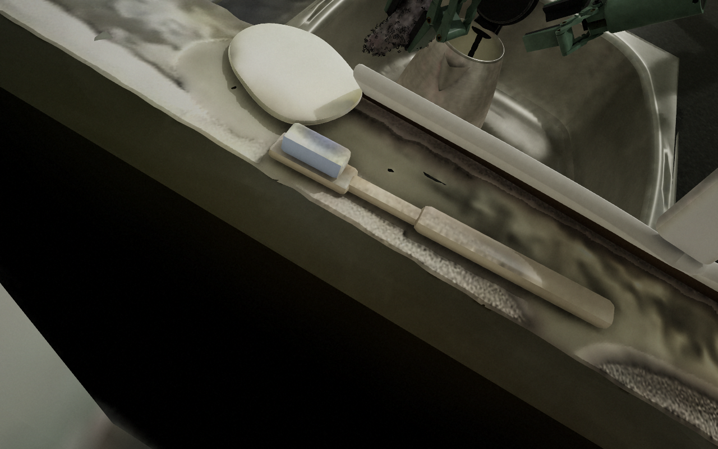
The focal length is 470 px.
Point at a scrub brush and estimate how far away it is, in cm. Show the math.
Location: (308, 148)
Endpoints: (279, 137), (613, 313)
Size in the image = sqrt((613 - 279)**2 + (313 - 137)**2) = 378 px
Physical size ~ 13.9 cm
Depth = focal length * physical size / size in the image = 470 * 13.9 / 378 = 17.3 cm
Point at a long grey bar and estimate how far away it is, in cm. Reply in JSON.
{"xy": [695, 254], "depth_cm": 14.0}
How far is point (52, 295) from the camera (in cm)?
36.9
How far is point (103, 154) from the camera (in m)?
0.167
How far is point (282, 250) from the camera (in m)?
0.160
